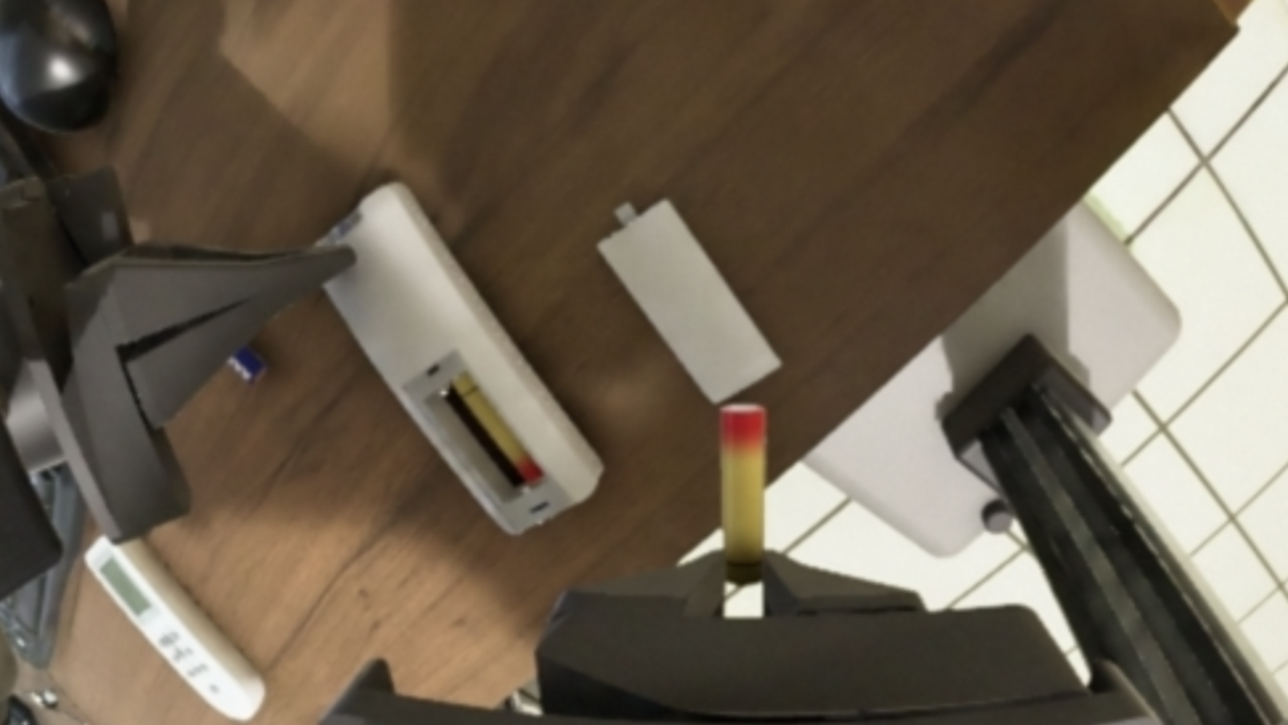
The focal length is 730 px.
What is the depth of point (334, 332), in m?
0.24
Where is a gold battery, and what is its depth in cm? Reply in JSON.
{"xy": [733, 538], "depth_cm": 16.6}
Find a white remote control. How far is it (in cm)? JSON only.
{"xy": [408, 265], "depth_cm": 21.0}
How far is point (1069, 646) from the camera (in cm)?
122.4
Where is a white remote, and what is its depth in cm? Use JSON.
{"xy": [138, 572], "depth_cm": 26.3}
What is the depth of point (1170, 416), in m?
1.06
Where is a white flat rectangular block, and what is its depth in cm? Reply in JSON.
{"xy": [662, 271], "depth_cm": 22.4}
